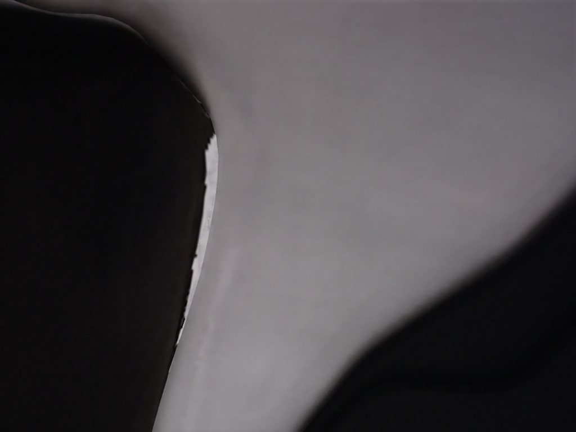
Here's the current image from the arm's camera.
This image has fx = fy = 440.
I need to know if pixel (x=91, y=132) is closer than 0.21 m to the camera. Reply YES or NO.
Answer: YES
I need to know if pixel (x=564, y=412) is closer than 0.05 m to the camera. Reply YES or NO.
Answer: NO
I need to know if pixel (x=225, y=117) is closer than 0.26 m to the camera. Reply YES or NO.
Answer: YES
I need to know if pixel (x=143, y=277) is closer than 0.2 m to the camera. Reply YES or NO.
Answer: YES
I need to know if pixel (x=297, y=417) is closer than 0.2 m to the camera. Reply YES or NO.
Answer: YES
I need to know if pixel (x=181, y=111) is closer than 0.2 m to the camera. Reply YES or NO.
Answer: YES
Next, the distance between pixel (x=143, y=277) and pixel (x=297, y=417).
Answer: 0.065 m
